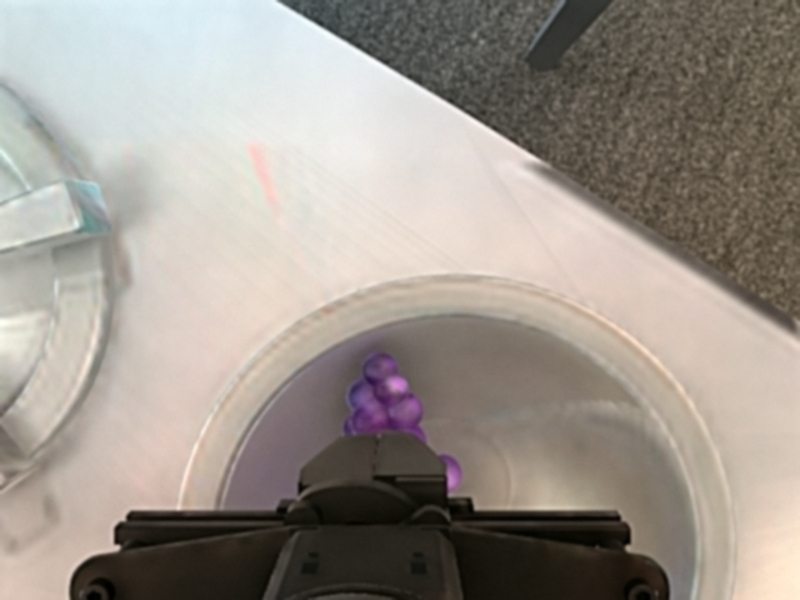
- forward TCP travel left to the spot at (195, 326): 3 cm
- forward TCP travel left to the spot at (413, 410): 5 cm
- forward TCP travel left to the spot at (410, 250): 3 cm
- side offset from the jaws to the spot at (195, 326): Left: 5 cm
- the spot at (413, 410) side-to-side offset from the fingertips: Right: 1 cm
